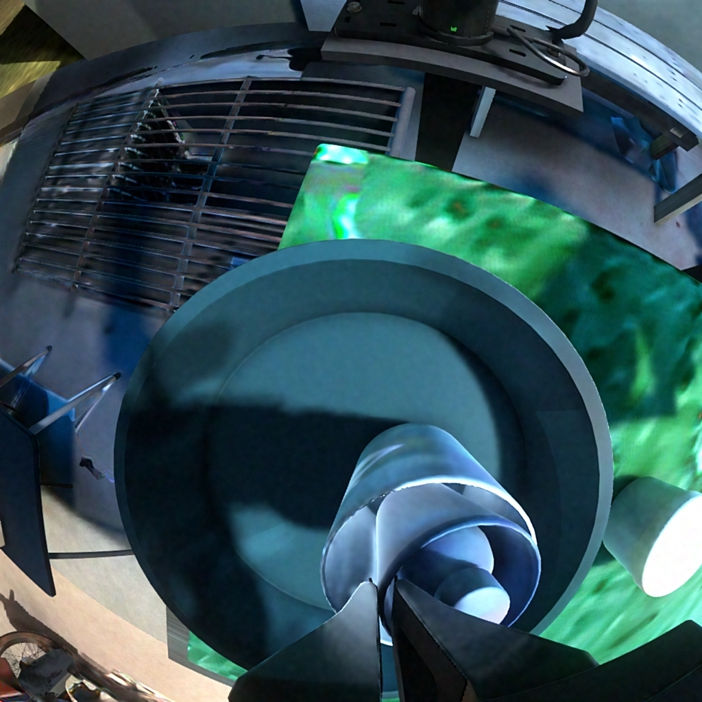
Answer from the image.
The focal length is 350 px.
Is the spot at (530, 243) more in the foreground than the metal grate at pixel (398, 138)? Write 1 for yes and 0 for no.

1

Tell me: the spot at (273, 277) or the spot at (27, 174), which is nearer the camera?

The spot at (273, 277)

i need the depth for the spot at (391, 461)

Approx. 132 mm

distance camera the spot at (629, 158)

Approx. 722 mm

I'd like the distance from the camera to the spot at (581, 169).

Approx. 747 mm

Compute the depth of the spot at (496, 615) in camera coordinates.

Approx. 76 mm

